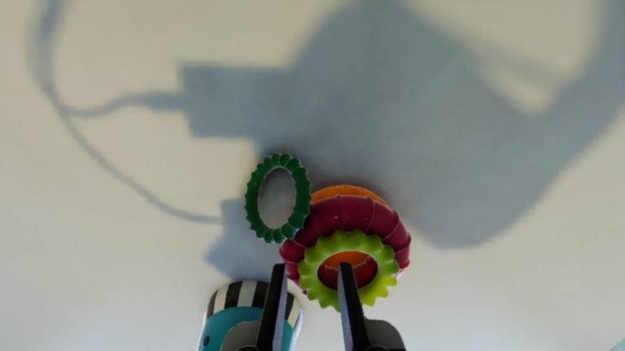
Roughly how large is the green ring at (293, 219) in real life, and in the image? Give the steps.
Real size ≈ 6.1 cm
Edges: (278, 152), (278, 243)
Size in pixels = 243 − 152 = 91 px
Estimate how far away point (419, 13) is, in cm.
12.0
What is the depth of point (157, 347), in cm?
24.6
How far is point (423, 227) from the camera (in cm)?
18.0
